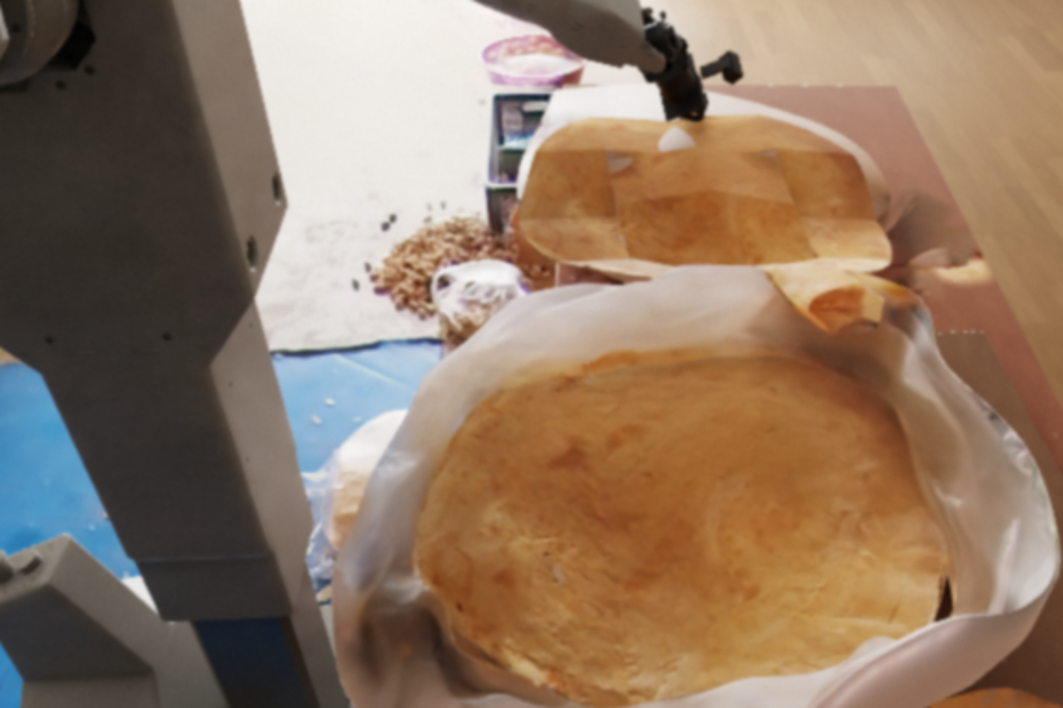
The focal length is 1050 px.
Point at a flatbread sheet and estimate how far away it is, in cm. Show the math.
Position in the image: (723, 177)
Edge pixels: (520, 200), (869, 192)
Size in the image = √((869 − 520)² + (200 − 192)²) = 349 px
Real size ≈ 56.0 cm
Distance = focal length × real size ÷ size in the image = 1050 × 56.0 ÷ 349 = 168.5 cm
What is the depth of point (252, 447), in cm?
113.7
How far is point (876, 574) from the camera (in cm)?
109.0
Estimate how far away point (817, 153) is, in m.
1.715
